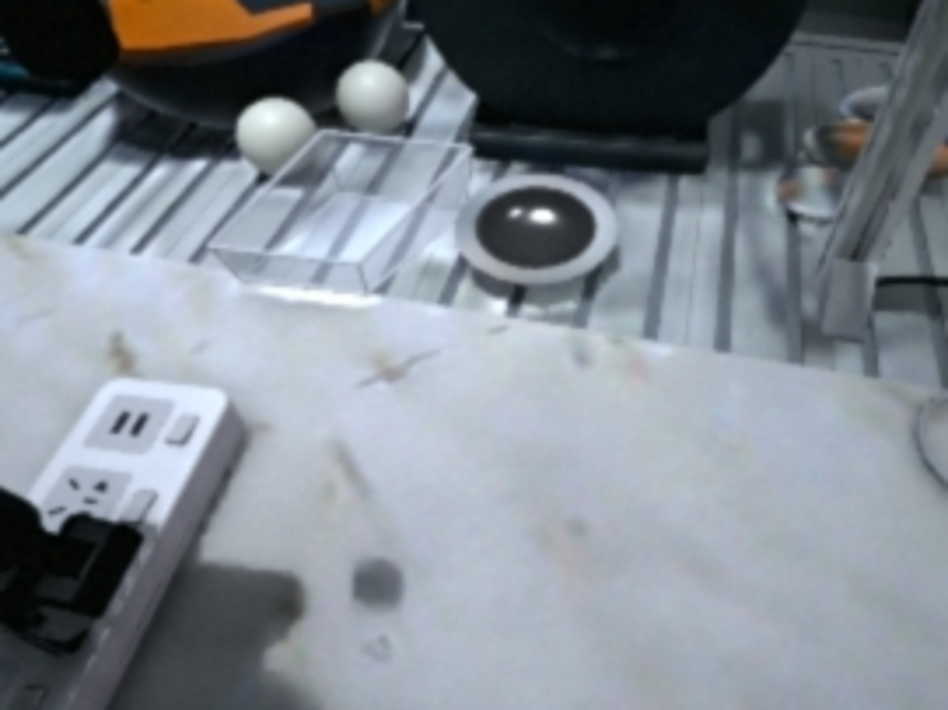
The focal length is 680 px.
The small dish is approximately 11.0cm in width.
The real width of the open-top rectangular container is roughly 13.9cm.
